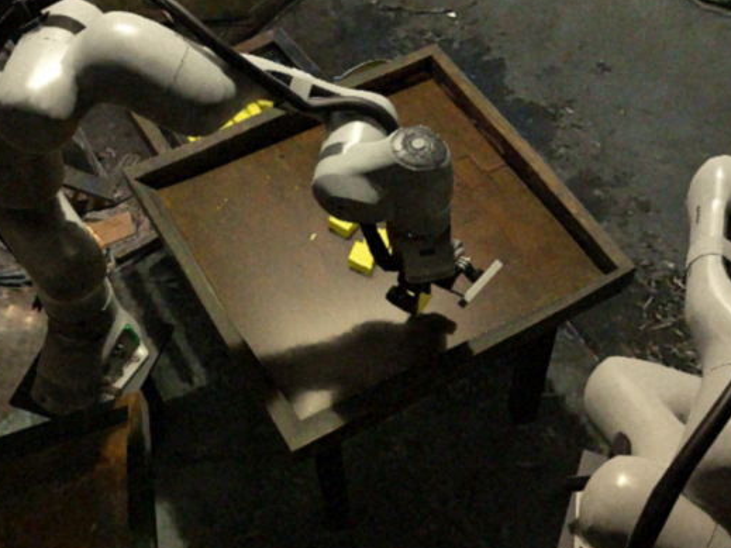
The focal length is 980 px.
[INFO] distance the surface at (x=224, y=223) to the surface at (x=542, y=355): 2 feet.
[INFO] distance from camera to the surface at (x=64, y=50): 4 feet.
[INFO] the surface at (x=224, y=223) vs the surface at (x=219, y=58) farther: The surface at (x=224, y=223).
[INFO] larger camera distance the surface at (x=609, y=368) or the surface at (x=279, y=41): The surface at (x=279, y=41).
[INFO] the surface at (x=431, y=50) distance from viewpoint: 6 feet.
[INFO] distance from the surface at (x=279, y=41) to the surface at (x=64, y=50): 3 feet.
[INFO] distance camera to the surface at (x=542, y=355): 6 feet.
